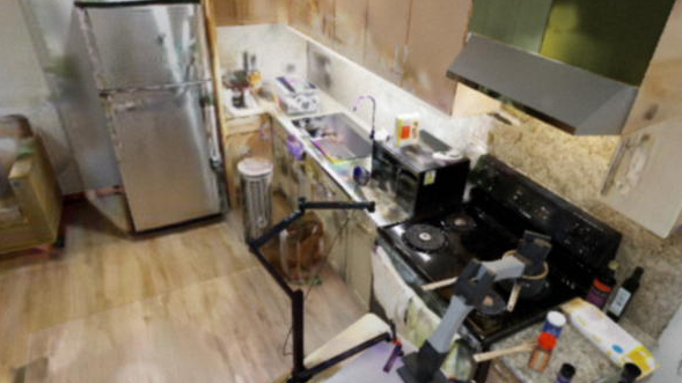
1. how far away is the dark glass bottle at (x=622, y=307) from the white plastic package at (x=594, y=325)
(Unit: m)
roughly 0.15 m
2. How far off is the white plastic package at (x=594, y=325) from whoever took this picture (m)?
roughly 1.69 m
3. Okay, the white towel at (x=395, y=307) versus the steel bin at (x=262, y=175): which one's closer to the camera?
the white towel
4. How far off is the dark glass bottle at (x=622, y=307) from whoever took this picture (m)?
roughly 1.73 m
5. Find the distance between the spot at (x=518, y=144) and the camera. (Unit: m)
roughly 2.13 m
